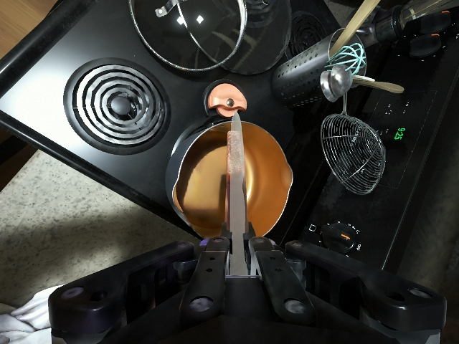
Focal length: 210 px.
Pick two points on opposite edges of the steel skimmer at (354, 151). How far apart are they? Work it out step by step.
Real size ≈ 13.9 cm
Opposite edges: (327, 116), (378, 182)
Apparent size = √((378 − 327)² + (182 − 116)²) = 83 px
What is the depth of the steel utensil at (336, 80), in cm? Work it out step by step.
Real size ≈ 4.8 cm
Opposite edges: (331, 71), (344, 93)
Apparent size = √((344 − 331)² + (93 − 71)²) = 26 px
Distance from the camera = focal length × real size ÷ apparent size = 210 × 4.8 ÷ 26 = 38.8 cm
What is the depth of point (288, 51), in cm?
58.9
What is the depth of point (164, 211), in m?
0.453
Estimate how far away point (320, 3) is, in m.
0.629
